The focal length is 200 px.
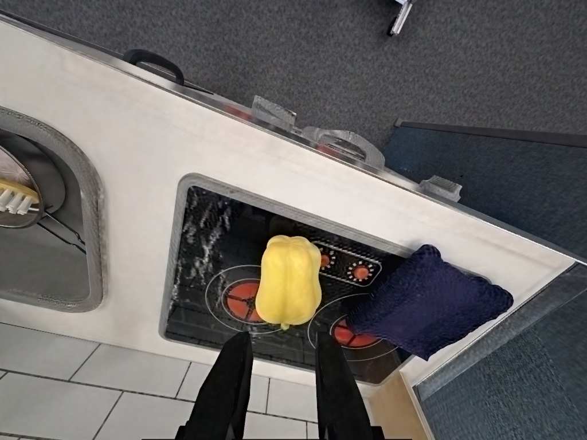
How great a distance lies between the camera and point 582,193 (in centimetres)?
27.7

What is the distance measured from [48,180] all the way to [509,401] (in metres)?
0.621

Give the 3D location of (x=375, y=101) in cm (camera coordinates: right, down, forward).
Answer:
(28.7, -41.6, 70.7)

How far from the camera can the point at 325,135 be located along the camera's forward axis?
0.870 ft

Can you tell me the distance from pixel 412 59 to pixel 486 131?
1.332 ft

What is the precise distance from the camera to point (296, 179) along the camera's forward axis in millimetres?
141

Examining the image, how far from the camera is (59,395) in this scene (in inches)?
7.26

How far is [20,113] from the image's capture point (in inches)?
4.81

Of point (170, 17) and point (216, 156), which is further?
point (170, 17)

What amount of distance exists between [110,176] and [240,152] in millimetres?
94

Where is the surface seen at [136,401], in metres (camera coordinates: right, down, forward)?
(-0.155, 0.179, 0.199)

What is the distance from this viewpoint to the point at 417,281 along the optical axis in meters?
0.147

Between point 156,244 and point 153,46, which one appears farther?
point 153,46

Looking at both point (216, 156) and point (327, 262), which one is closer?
point (216, 156)

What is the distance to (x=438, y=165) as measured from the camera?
51.8cm

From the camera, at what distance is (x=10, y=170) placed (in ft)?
0.670

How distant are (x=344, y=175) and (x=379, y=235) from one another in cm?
6.0
